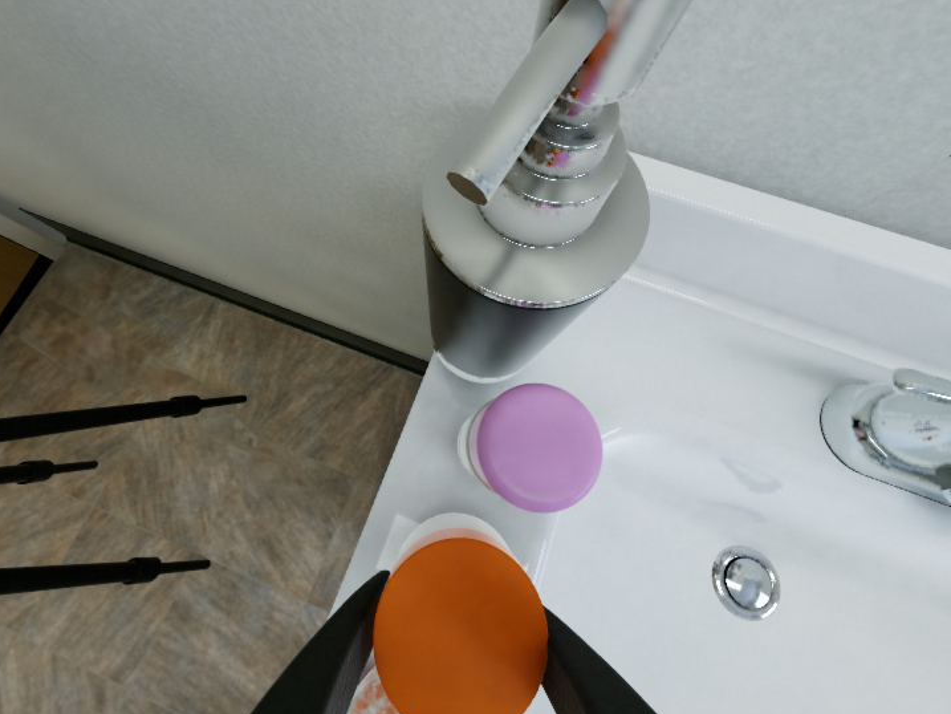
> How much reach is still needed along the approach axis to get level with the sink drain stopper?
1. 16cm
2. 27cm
1. 16cm
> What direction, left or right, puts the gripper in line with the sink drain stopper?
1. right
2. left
1. right
